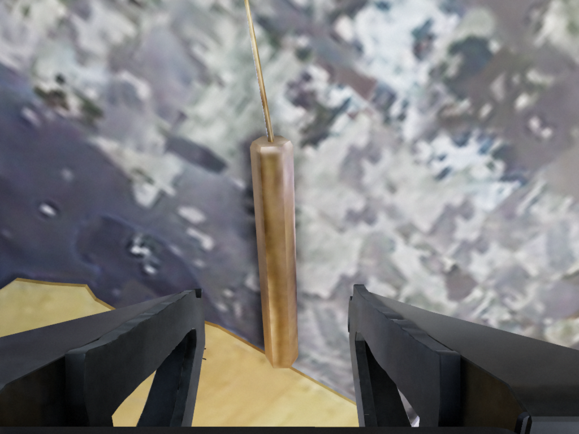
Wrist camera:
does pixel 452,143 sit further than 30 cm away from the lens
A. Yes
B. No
B
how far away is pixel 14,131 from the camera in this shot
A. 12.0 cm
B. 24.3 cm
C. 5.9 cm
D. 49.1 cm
A
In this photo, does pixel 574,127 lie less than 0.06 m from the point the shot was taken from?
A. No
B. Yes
A
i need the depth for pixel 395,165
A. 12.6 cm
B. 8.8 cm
A
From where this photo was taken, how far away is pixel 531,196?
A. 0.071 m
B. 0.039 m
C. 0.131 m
C
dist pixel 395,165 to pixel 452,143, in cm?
1.6 cm
